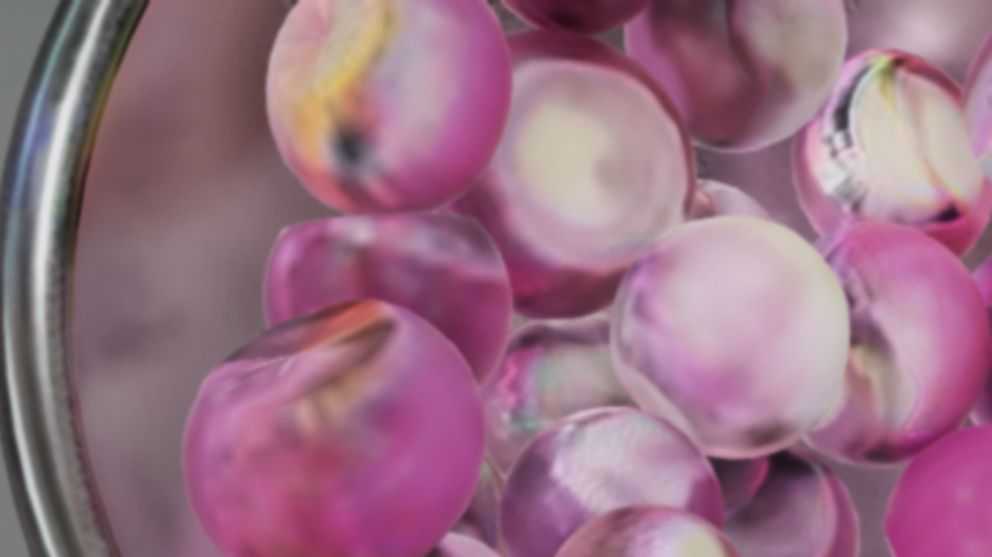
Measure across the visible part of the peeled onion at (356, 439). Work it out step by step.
Physical size ~ 5.6 cm
Endpoints: (195, 520), (475, 380)
Size in the image = sqrt((475 - 195)**2 + (520 - 380)**2) = 313 px
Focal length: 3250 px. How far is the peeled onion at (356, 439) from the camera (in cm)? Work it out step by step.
Depth = focal length * physical size / size in the image = 3250 * 5.6 / 313 = 58.1 cm
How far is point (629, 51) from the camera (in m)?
0.690
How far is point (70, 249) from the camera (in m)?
0.593
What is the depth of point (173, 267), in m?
0.632
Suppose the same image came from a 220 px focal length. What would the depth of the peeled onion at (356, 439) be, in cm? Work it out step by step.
Depth = focal length * physical size / size in the image = 220 * 5.6 / 313 = 3.9 cm
